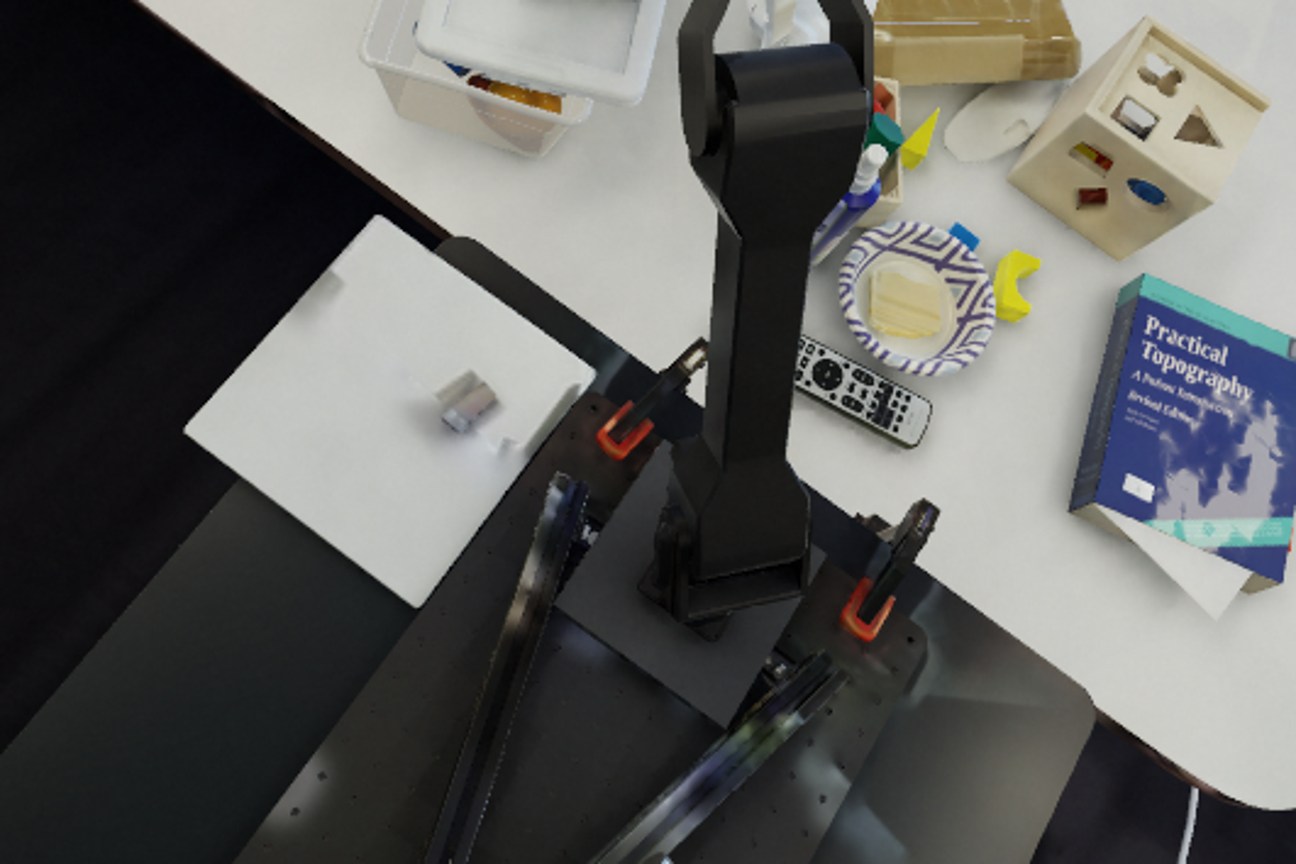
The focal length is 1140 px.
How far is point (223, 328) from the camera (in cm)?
173.2
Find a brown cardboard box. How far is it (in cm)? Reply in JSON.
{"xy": [992, 13], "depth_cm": 113.7}
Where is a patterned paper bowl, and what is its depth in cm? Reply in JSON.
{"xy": [916, 247], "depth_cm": 107.9}
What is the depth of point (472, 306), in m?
0.85
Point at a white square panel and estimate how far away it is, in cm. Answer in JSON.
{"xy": [442, 377], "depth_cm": 82.9}
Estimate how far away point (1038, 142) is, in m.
1.11
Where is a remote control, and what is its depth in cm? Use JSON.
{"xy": [840, 389], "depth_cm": 101.7}
